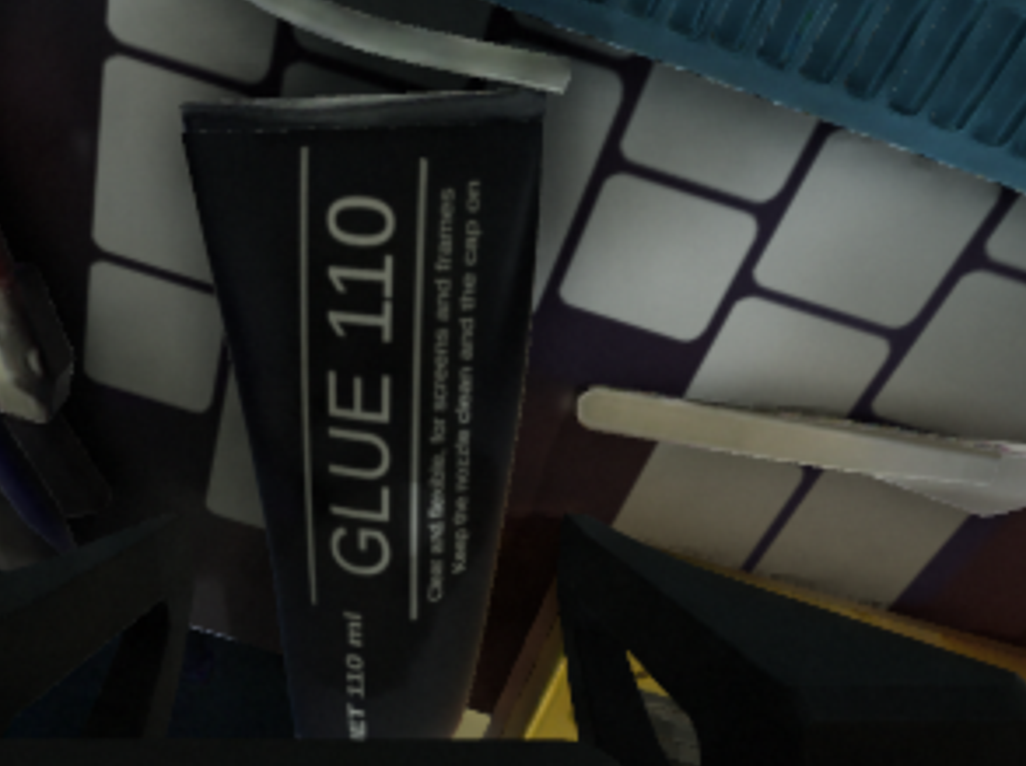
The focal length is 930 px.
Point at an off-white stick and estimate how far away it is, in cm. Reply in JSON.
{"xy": [887, 456], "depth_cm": 16.4}
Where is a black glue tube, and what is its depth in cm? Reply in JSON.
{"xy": [376, 596], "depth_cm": 16.4}
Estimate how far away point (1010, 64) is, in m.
0.13
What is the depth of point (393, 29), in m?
0.13
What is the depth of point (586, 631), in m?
0.13
